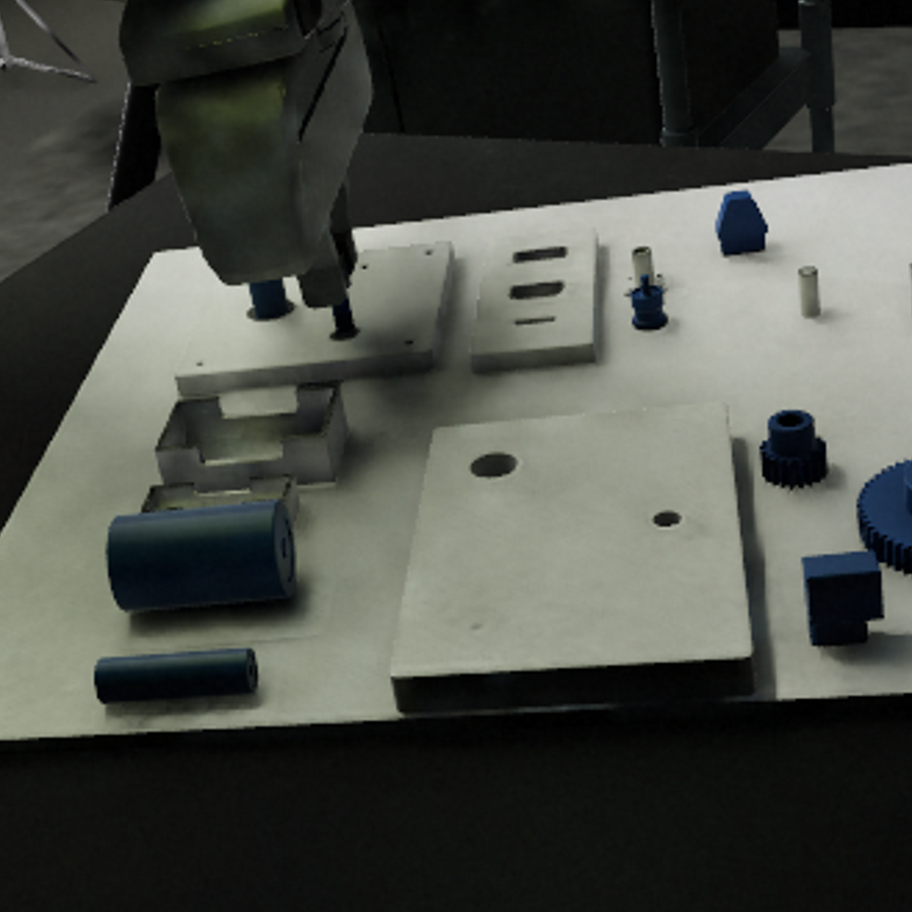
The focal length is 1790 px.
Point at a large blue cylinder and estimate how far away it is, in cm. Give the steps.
Pixel: (239, 547)
Endpoints: (108, 566), (296, 547)
Apparent size = sqrt((296 - 108)^2 + (566 - 547)^2) = 189 px
Actual size: about 6.4 cm
Depth = focal length * actual size / apparent size = 1790 * 6.4 / 189 = 60.6 cm
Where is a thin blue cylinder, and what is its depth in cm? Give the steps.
Pixel: (167, 677)
Endpoints: (94, 681), (257, 670)
Apparent size = sqrt((257 - 94)^2 + (681 - 670)^2) = 163 px
Actual size: about 5.2 cm
Depth = focal length * actual size / apparent size = 1790 * 5.2 / 163 = 57.1 cm
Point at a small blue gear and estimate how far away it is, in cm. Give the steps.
Pixel: (799, 461)
Endpoints: (787, 410), (797, 484)
Apparent size = sqrt((797 - 787)^2 + (484 - 410)^2) = 75 px
Actual size: about 2.5 cm
Depth = focal length * actual size / apparent size = 1790 * 2.5 / 75 = 59.7 cm
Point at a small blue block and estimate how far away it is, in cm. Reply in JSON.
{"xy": [749, 237], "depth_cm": 76.8}
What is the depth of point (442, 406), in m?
0.704
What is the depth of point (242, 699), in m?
0.560
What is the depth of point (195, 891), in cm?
49.7
